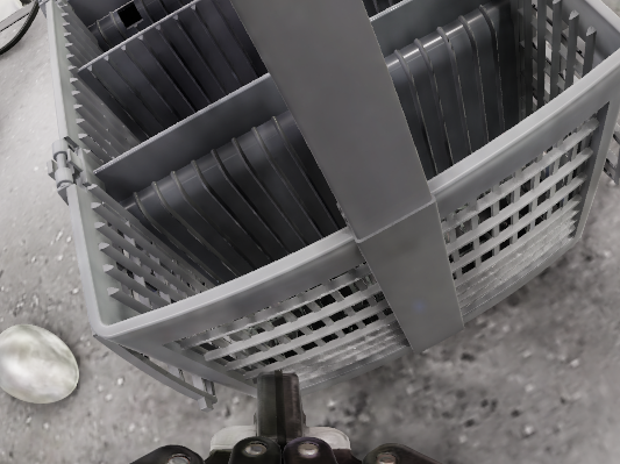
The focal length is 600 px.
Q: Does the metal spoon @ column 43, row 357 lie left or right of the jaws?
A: Left for the metal spoon @ column 43, row 357.
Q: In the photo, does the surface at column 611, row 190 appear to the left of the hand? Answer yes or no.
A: No.
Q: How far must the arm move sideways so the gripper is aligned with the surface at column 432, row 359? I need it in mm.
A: Something like 61mm to the right.
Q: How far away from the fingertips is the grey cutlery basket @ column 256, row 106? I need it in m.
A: I estimate 0.090m.
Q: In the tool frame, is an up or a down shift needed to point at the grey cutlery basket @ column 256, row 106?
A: Move up.
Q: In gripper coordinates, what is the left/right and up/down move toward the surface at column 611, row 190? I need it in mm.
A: Move 141mm to the right and 52mm up.
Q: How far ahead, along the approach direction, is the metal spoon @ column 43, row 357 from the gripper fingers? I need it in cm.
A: 8.2cm.
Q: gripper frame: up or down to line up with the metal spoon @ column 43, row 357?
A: It's down in the gripper's frame.
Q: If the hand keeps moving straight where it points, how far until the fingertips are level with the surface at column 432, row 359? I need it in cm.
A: Something like 3.6cm.
